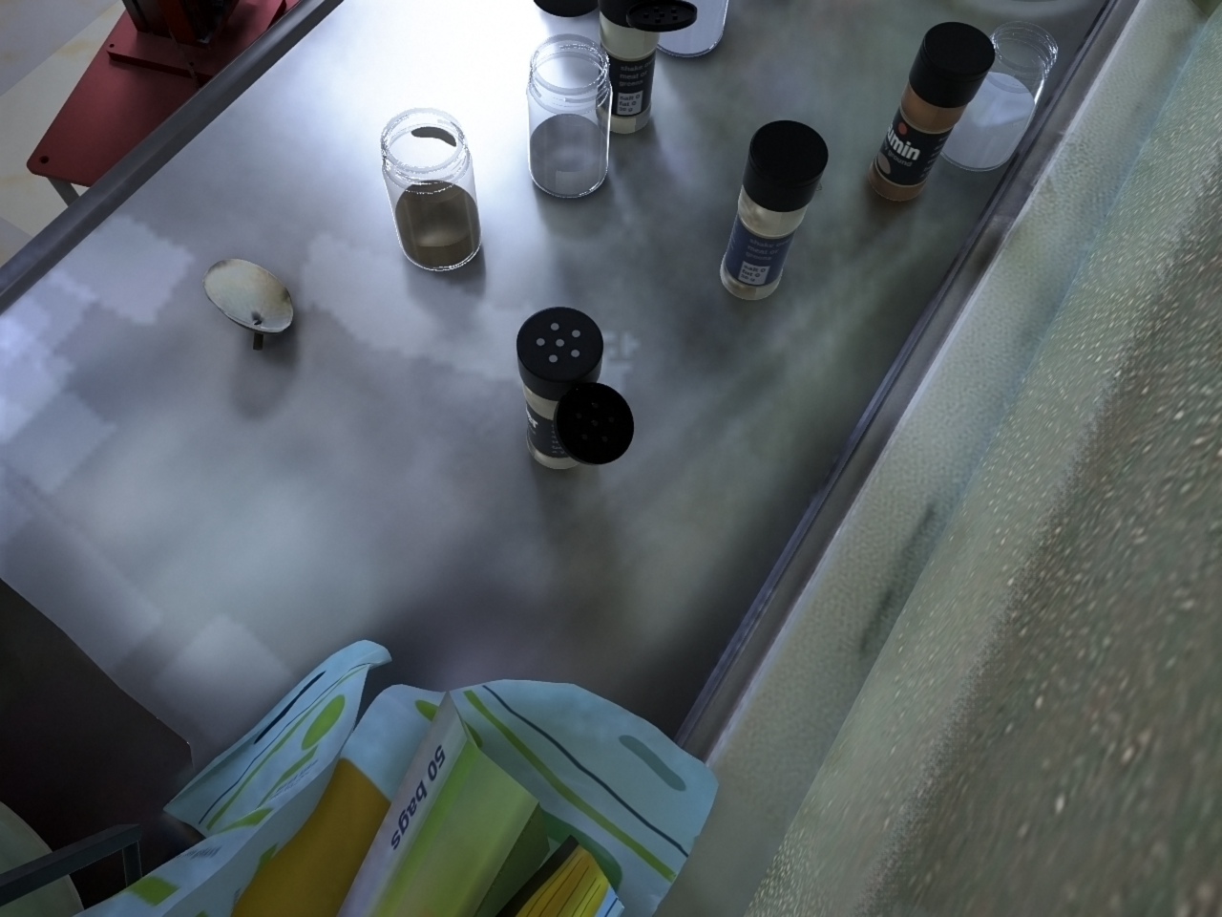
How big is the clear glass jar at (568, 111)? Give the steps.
Real size ≈ 9.8 cm
Edges: (568, 33), (568, 197)
Apparent size = 197 - 33 = 164 px
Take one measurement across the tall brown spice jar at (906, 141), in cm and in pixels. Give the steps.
Real size ≈ 3.5 cm
Edges: (887, 133), (938, 155)
Apparent size = sqrt((938 - 887)^2 + (155 - 133)^2) = 56 px
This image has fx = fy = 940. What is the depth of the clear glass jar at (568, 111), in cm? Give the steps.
Distance from the camera = focal length * real size / apparent size = 940 * 9.8 / 164 = 56.2 cm
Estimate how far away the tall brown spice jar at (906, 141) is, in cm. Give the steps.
Distance from the camera = focal length * real size / apparent size = 940 * 3.5 / 56 = 58.8 cm
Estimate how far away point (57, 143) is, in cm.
120.4
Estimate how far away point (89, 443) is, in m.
0.530
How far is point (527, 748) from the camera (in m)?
0.369
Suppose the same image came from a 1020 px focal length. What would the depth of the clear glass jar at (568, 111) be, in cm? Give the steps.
Distance from the camera = focal length * real size / apparent size = 1020 * 9.8 / 164 = 61.0 cm
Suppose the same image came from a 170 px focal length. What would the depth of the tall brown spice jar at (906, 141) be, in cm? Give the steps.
Distance from the camera = focal length * real size / apparent size = 170 * 3.5 / 56 = 10.6 cm
